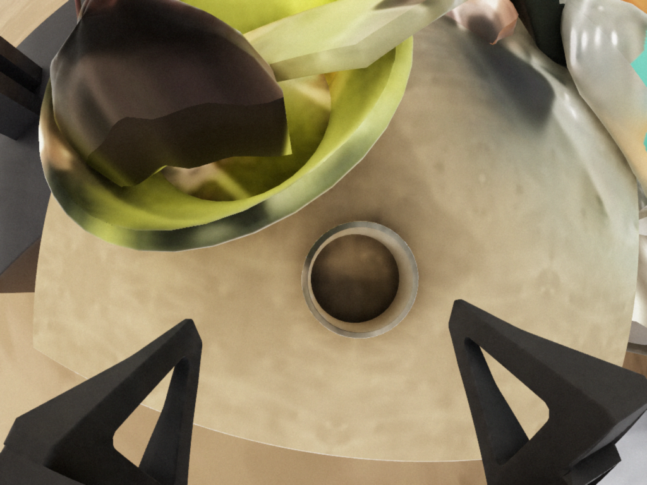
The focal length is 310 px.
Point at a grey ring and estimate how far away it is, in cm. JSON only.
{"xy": [359, 329], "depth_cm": 14.8}
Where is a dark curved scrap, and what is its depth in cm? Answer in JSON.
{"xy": [123, 101], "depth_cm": 8.8}
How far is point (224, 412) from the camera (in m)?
0.163
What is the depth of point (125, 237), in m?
0.096
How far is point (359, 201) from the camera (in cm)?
17.5
